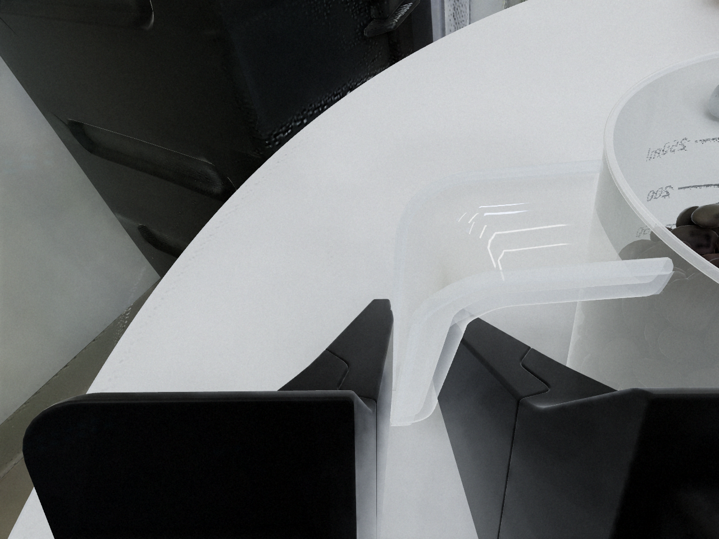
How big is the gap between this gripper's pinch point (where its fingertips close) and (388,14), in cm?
49.3

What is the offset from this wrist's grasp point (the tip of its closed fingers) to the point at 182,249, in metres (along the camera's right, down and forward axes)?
(-0.336, -0.050, 0.717)

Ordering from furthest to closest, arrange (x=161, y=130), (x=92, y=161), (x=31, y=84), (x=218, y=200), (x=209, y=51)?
1. (x=92, y=161)
2. (x=31, y=84)
3. (x=218, y=200)
4. (x=161, y=130)
5. (x=209, y=51)

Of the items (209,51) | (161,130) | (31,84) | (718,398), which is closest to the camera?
(718,398)

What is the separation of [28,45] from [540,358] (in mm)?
738

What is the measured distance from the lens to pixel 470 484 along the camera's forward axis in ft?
0.268

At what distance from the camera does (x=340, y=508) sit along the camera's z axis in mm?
42

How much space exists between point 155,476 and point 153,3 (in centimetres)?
45.5

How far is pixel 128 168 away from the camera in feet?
2.215

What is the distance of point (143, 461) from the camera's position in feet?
0.129

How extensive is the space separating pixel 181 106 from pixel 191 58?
0.246ft

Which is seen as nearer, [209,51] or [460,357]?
[460,357]

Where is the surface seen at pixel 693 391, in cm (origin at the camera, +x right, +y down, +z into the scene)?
(2.8, 1.0, 3.7)

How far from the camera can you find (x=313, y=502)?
41 millimetres

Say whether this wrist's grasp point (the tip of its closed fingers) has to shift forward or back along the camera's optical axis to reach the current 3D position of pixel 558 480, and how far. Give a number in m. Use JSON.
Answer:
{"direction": "back", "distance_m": 0.061}

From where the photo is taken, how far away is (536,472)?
0.186 ft

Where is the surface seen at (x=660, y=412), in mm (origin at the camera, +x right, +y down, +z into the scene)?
(25, 12, 37)

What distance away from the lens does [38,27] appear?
531mm

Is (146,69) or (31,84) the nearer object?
(146,69)

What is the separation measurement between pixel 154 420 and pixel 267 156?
1.473 feet

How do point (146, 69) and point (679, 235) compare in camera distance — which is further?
point (146, 69)

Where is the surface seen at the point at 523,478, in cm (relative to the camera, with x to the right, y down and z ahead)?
(2.2, 2.8, 6.1)

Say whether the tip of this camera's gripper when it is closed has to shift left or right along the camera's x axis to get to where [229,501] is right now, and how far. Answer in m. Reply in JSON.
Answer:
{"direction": "left", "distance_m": 0.023}

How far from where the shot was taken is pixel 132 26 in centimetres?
43.0

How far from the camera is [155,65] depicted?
449 millimetres

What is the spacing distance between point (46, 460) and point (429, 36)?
2.316 feet

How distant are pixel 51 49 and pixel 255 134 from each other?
32.5 cm
